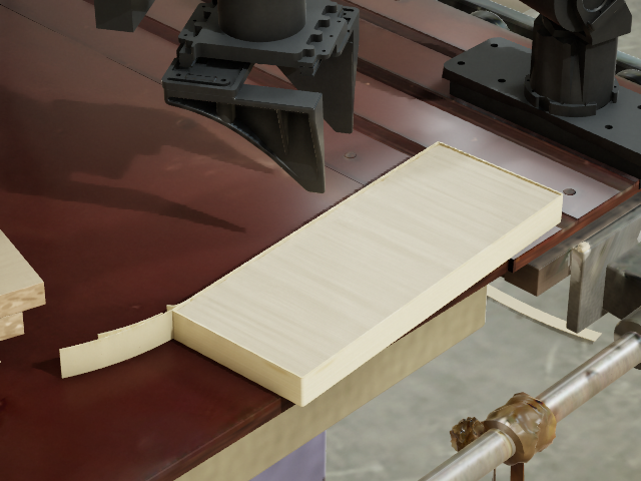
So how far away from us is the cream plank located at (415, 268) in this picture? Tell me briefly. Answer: The camera is 134cm from the cream plank located at (415, 268).
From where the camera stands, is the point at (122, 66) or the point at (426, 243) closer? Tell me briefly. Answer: The point at (426, 243) is closer to the camera.
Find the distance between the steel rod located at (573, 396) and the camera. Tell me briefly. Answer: Depth: 134cm.
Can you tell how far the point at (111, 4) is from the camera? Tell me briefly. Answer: Estimated at 130cm.
